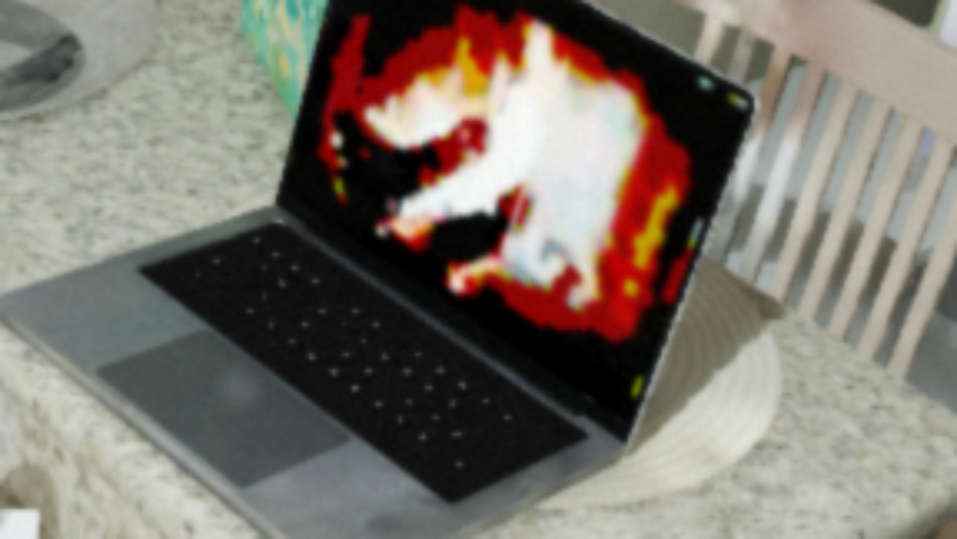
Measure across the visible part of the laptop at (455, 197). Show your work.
Physical span ≈ 34.3 cm
Opposite edges: (214, 495), (607, 11)
Apparent span = sqrt((607 - 214)^2 + (495 - 11)^2) = 623 px
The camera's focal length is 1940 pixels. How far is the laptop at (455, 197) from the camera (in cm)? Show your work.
Depth = focal length * physical span / apparent span = 1940 * 34.3 / 623 = 106.8 cm
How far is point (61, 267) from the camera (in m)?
1.19
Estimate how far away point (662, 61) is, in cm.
104.5
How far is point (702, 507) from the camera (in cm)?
110.4
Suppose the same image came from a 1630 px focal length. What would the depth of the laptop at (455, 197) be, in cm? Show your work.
Depth = focal length * physical span / apparent span = 1630 * 34.3 / 623 = 89.7 cm
